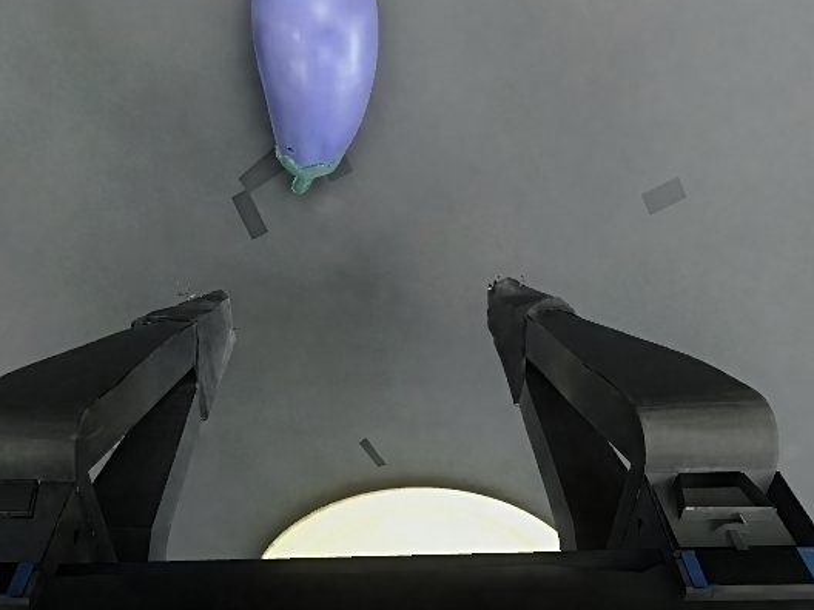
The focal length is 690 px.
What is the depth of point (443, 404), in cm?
30.4
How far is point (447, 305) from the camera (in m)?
0.281
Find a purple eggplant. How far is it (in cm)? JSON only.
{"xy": [307, 28], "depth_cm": 19.6}
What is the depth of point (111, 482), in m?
0.129
